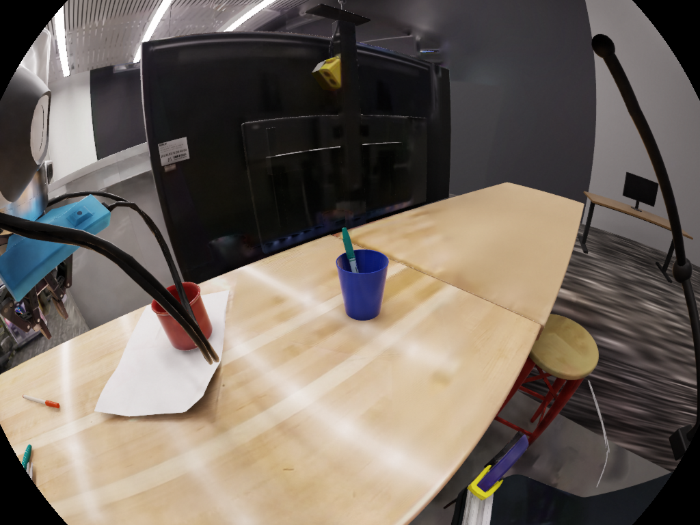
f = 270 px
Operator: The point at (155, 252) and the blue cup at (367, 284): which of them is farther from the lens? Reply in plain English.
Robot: The point at (155, 252), I'd say.
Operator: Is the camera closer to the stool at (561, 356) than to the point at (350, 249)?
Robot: no
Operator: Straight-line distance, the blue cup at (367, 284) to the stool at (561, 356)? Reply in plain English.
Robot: The distance is about 78.0 centimetres.
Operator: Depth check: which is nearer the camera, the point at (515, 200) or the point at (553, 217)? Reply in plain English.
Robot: The nearer one is the point at (553, 217).
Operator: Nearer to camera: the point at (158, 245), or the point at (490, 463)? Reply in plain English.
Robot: The point at (490, 463) is closer to the camera.
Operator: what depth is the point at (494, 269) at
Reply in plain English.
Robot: It's about 55.4 centimetres away.
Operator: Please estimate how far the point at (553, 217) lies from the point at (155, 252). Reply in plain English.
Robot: That's roughly 192.1 centimetres.
